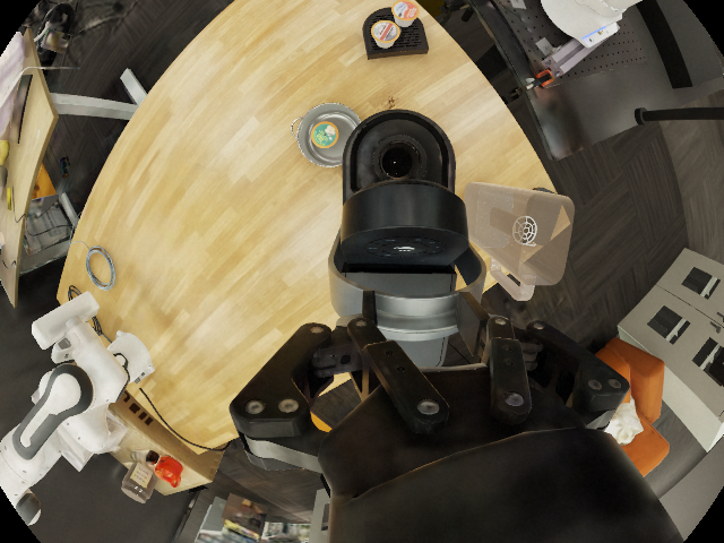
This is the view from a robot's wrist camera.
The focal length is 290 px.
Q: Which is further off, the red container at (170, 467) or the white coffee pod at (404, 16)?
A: the red container
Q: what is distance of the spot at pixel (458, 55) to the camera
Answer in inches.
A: about 17.8 inches
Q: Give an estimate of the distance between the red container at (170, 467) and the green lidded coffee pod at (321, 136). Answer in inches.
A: about 51.1 inches
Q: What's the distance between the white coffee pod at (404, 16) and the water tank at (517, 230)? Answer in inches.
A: about 16.7 inches
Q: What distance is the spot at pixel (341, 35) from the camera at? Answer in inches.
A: about 17.7 inches
